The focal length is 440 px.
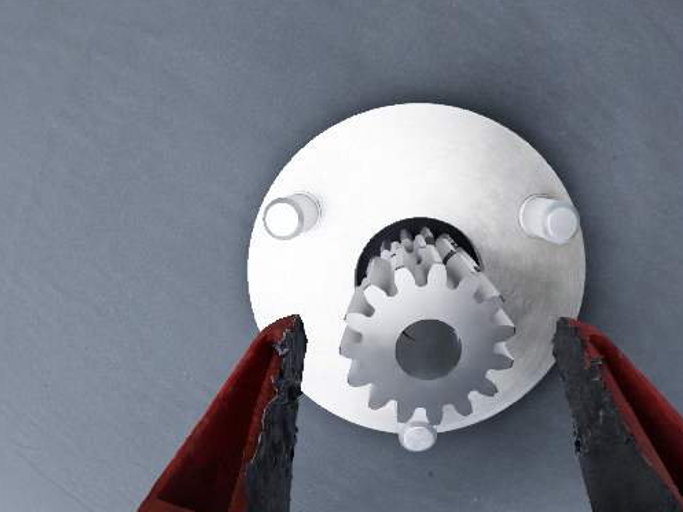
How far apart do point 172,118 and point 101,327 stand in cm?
11.0

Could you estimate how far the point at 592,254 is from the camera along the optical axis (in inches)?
6.39

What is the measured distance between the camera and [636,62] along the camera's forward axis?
0.475 feet

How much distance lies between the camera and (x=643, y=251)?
0.521 feet

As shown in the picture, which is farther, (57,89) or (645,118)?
(57,89)

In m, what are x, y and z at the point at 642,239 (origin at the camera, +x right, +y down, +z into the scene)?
(0.130, -0.007, 0.158)

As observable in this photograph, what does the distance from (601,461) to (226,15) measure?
0.199m

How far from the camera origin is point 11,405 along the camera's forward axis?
221 mm

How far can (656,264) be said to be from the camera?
0.159 metres

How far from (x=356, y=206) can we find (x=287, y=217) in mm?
33

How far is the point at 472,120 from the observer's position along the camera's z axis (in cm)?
15.2

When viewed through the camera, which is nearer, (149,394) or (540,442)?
(540,442)

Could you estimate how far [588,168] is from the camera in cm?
15.6

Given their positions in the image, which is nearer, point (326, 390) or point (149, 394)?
point (326, 390)

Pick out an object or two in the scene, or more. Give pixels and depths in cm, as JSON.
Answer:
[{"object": "gear", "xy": [371, 346], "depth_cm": 10.0}]

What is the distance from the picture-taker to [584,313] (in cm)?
16.7

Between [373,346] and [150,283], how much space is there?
131mm

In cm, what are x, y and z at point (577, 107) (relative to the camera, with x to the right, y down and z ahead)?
(9.6, -6.1, 15.3)
